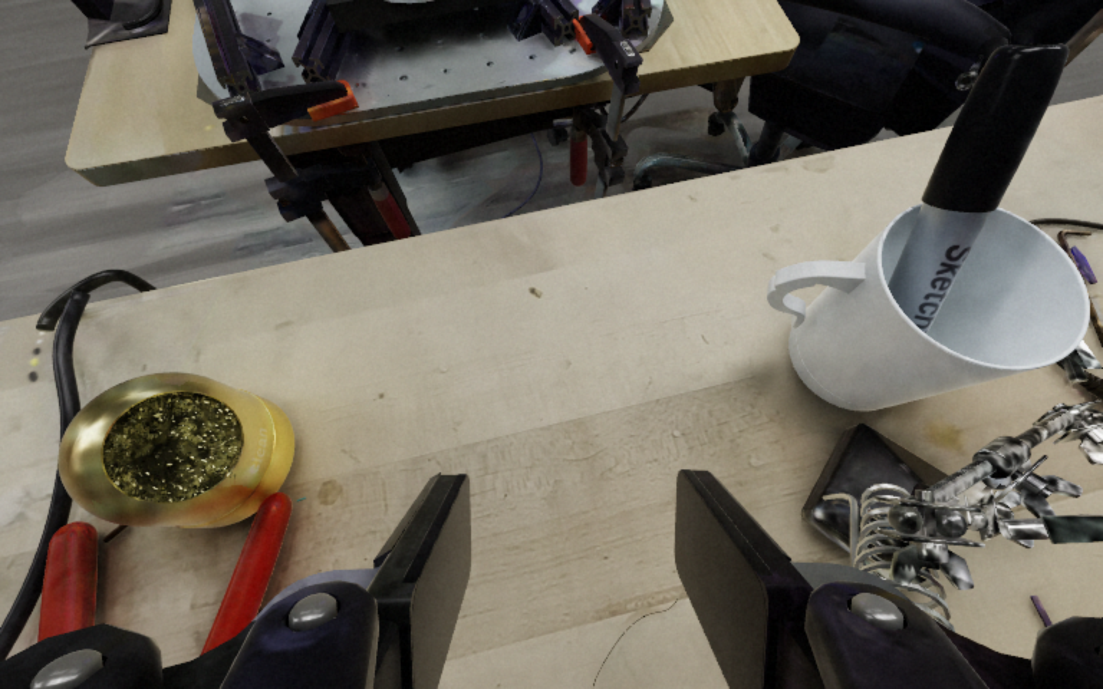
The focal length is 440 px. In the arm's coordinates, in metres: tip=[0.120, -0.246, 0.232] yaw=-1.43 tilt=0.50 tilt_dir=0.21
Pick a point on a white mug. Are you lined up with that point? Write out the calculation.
White mug: at (1026, 270)
Going straight down, the gripper lands at: (569, 517)
Offset right in the picture ≈ 0.186 m
Offset up in the picture ≈ 0.093 m
Picture right, in the arm's axes = (cos(yaw), sin(yaw)) = (cos(-1.43), sin(-1.43)) = (0.140, -0.990)
Picture up, in the arm's axes = (-sin(yaw), cos(yaw)) = (0.990, 0.140)
Move = offset right · picture right + offset up · picture up = 0.186 · (0.140, -0.990) + 0.093 · (0.990, 0.140) = (0.118, -0.171) m
Goal = tip + move = (0.120, -0.246) + (0.118, -0.171) = (0.238, -0.417) m
Distance to move = √(0.118² + (-0.171)²) = 0.208 m
Lined up (within 0.02 m)? 0.208 ≥ 0.02, so no
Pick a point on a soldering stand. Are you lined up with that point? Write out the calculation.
Soldering stand: at (911, 523)
Going straight down, the gripper lands at: (569, 517)
Offset right in the picture ≈ 0.091 m
Offset up in the picture ≈ -0.002 m
Picture right, in the arm's axes = (cos(yaw), sin(yaw)) = (cos(-1.43), sin(-1.43)) = (0.140, -0.990)
Picture up, in the arm's axes = (-sin(yaw), cos(yaw)) = (0.990, 0.140)
Move = offset right · picture right + offset up · picture up = 0.091 · (0.140, -0.990) + (-0.002) · (0.990, 0.140) = (0.011, -0.090) m
Goal = tip + move = (0.120, -0.246) + (0.011, -0.090) = (0.131, -0.336) m
Distance to move = √(0.011² + (-0.090)²) = 0.091 m
Lined up (within 0.02 m)? 0.091 ≥ 0.02, so no
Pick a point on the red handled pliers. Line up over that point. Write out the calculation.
Red handled pliers: at (62, 564)
Going straight down, the gripper lands at: (569, 517)
Offset right in the picture ≈ -0.232 m
Offset up in the picture ≈ -0.021 m
Picture right, in the arm's axes = (cos(yaw), sin(yaw)) = (cos(-1.43), sin(-1.43)) = (0.140, -0.990)
Picture up, in the arm's axes = (-sin(yaw), cos(yaw)) = (0.990, 0.140)
Move = offset right · picture right + offset up · picture up = -0.232 · (0.140, -0.990) + (-0.021) · (0.990, 0.140) = (-0.053, 0.227) m
Goal = tip + move = (0.120, -0.246) + (-0.053, 0.227) = (0.067, -0.019) m
Distance to move = √((-0.053)² + 0.227²) = 0.233 m
Lined up to begin with (within 0.02 m)? 0.233 ≥ 0.02, so no
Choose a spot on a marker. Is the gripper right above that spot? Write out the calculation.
Marker: at (915, 272)
Going straight down, the gripper lands at: (569, 517)
Offset right in the picture ≈ 0.139 m
Offset up in the picture ≈ 0.091 m
Picture right, in the arm's axes = (cos(yaw), sin(yaw)) = (cos(-1.43), sin(-1.43)) = (0.140, -0.990)
Picture up, in the arm's axes = (-sin(yaw), cos(yaw)) = (0.990, 0.140)
Move = offset right · picture right + offset up · picture up = 0.139 · (0.140, -0.990) + 0.091 · (0.990, 0.140) = (0.110, -0.125) m
Goal = tip + move = (0.120, -0.246) + (0.110, -0.125) = (0.230, -0.371) m
Distance to move = √(0.110² + (-0.125)²) = 0.167 m
Lined up (within 0.02 m)? 0.167 ≥ 0.02, so no
